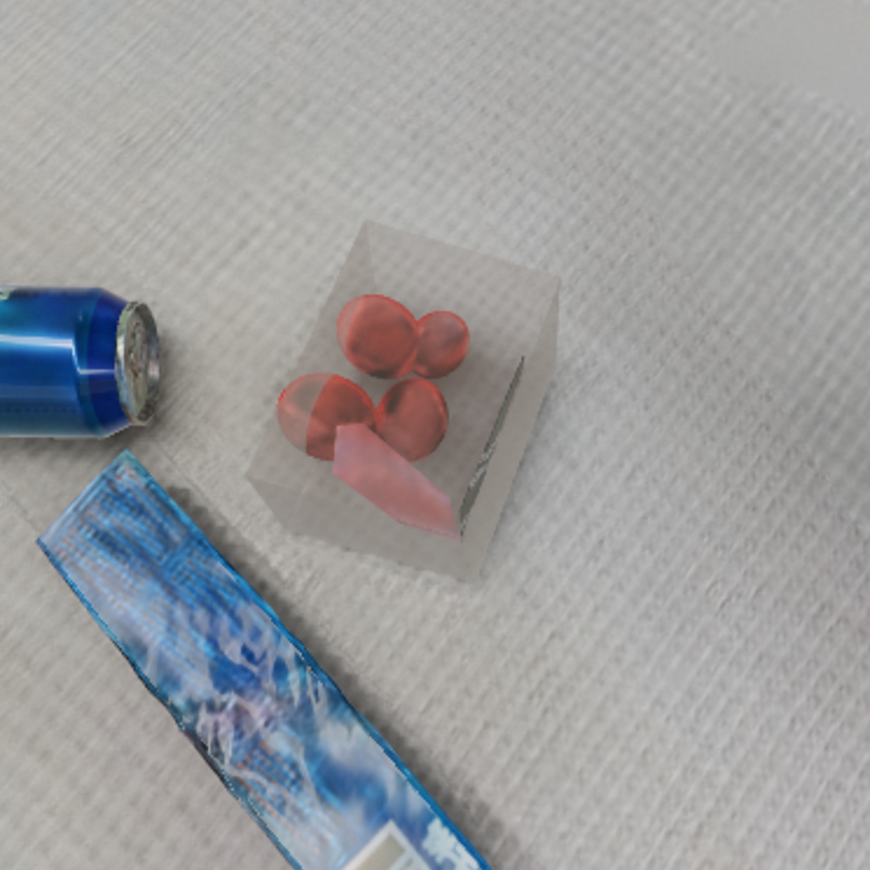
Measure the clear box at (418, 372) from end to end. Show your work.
True size ≈ 12.8 cm
Edge pixels: (353, 549), (464, 248)
Size in pixels = √((464 - 353)² + (549 - 248)²) = 321 px
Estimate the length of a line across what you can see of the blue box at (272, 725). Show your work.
True size ≈ 5.1 cm
Edge pixels: (216, 773), (331, 676)
Size in pixels = √((331 - 216)² + (773 - 676)²) = 150 px
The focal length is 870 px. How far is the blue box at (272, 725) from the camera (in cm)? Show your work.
Depth = focal length × true size / size in pixels = 870 × 5.1 / 150 = 29.6 cm
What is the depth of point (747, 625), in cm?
36.5
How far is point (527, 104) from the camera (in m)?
0.457
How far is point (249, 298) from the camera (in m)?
0.416
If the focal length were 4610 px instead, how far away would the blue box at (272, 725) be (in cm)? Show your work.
Depth = focal length × true size / size in pixels = 4610 × 5.1 / 150 = 156.7 cm
